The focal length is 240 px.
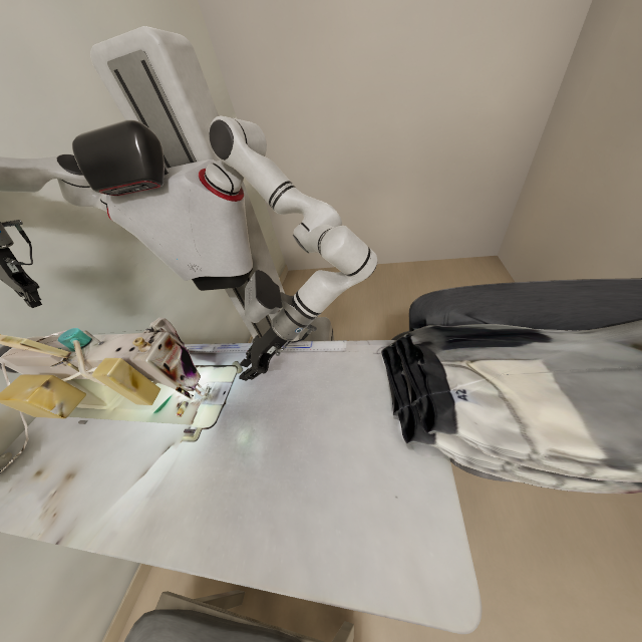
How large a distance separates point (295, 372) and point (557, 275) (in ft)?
5.539

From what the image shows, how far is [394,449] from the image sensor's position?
18.17 inches

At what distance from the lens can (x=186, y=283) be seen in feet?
4.039

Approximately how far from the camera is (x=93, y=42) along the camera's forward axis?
842 mm

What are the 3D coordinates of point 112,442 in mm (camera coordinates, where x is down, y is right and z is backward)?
(302, -517, -587)

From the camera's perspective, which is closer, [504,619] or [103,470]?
[103,470]

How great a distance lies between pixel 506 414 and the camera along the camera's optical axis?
0.426m

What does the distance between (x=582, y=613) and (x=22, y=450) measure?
1721mm

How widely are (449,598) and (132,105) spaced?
1.145 metres

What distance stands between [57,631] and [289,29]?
277.0cm

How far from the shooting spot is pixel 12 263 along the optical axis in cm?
47.1

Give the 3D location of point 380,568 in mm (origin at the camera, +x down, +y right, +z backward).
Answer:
(372, 90, -355)

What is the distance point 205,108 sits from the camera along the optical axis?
63.6 cm

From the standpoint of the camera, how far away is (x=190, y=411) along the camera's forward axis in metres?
0.608

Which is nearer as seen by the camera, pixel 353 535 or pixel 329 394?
pixel 353 535

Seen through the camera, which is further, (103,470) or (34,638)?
(34,638)

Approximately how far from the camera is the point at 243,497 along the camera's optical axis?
454 millimetres
